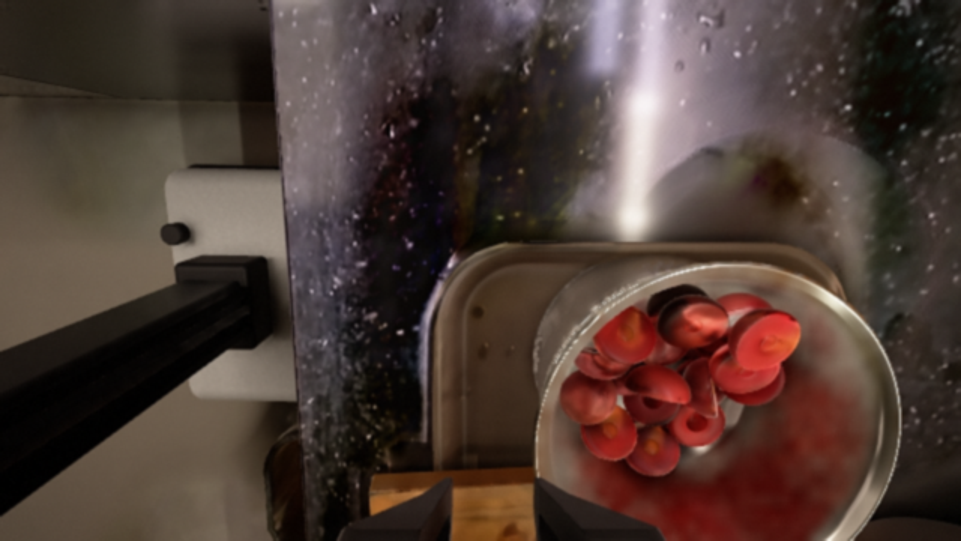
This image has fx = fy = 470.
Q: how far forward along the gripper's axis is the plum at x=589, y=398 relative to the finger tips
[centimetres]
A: Approx. 9.5 cm.
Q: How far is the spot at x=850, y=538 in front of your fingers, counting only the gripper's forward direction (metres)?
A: Still 0.050 m.
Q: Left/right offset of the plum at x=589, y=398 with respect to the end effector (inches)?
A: For the plum at x=589, y=398: 2.3 in right.
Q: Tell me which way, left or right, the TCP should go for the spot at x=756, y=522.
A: Right.
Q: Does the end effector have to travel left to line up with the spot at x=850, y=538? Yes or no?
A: No.
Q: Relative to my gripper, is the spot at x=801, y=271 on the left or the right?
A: Should be right.
